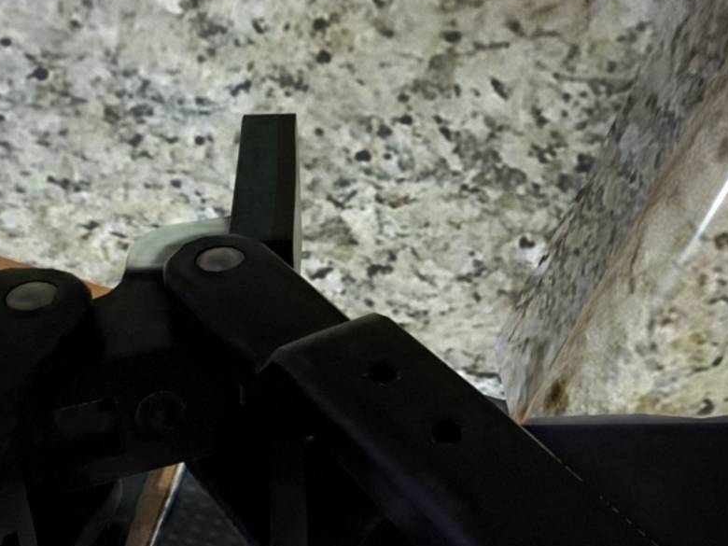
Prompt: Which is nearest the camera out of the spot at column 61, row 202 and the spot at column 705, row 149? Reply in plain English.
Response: From the camera's viewpoint, the closer of the spot at column 61, row 202 and the spot at column 705, row 149 is the spot at column 705, row 149.

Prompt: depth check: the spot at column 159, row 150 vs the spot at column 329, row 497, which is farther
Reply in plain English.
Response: Checking the spot at column 159, row 150 against the spot at column 329, row 497, the farther from the camera turns out to be the spot at column 159, row 150.

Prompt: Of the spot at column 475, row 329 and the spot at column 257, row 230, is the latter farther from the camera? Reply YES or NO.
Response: NO.

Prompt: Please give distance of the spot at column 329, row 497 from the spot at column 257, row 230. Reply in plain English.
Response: In the real scene, the spot at column 329, row 497 and the spot at column 257, row 230 are separated by 1.4 inches, point to point.

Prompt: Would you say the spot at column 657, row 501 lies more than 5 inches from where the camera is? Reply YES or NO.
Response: NO.

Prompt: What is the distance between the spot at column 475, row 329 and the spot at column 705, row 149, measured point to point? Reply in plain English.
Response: The direct distance between the spot at column 475, row 329 and the spot at column 705, row 149 works out to 6.8 inches.

